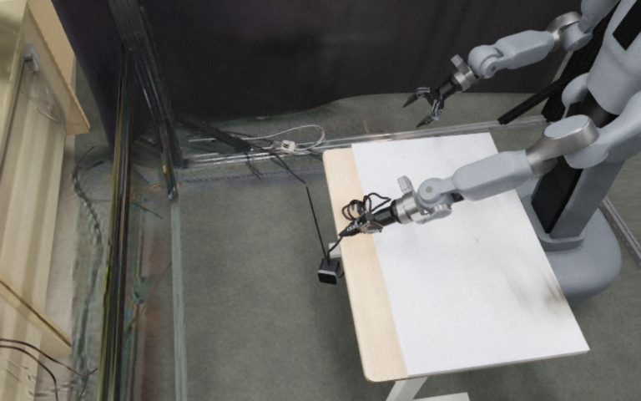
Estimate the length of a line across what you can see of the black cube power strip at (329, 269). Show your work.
Actual size ≈ 7.8 cm
Endpoints: (326, 283), (332, 259)
Apparent size = √((332 - 326)² + (283 - 259)²) = 25 px
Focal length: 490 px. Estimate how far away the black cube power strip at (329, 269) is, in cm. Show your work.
Depth = focal length · actual size / apparent size = 490 · 7.8 / 25 = 152.9 cm
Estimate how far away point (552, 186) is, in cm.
177.9
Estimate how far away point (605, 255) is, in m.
1.94
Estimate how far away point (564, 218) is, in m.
1.76
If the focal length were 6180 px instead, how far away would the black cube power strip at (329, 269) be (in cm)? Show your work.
Depth = focal length · actual size / apparent size = 6180 · 7.8 / 25 = 1928.2 cm
